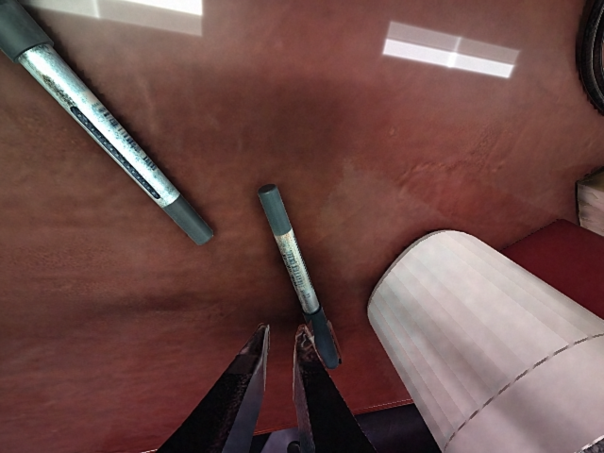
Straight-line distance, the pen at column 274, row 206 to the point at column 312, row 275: 0.055 m.
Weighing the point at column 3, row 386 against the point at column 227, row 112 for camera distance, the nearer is the point at column 227, row 112.
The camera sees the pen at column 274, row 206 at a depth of 0.118 m.
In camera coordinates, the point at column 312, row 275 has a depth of 0.155 m.
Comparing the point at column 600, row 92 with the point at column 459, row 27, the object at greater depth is the point at column 600, row 92.
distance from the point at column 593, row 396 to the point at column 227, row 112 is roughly 0.148 m
